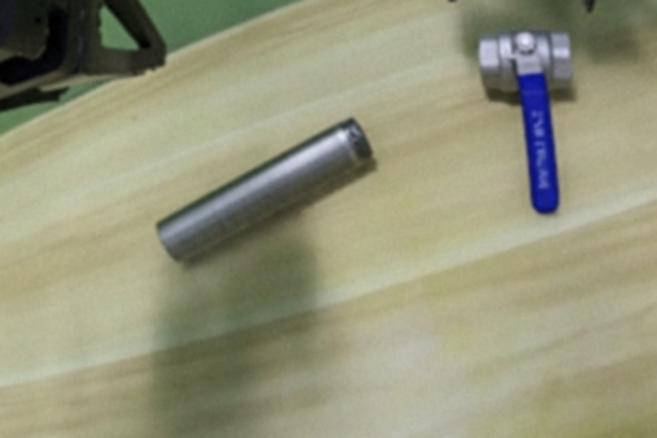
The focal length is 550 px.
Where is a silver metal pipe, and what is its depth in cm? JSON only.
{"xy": [300, 162], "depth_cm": 34.7}
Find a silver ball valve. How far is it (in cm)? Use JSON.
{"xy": [502, 60], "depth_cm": 31.8}
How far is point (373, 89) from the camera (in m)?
0.400
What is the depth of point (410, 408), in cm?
26.7
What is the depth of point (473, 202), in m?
0.315
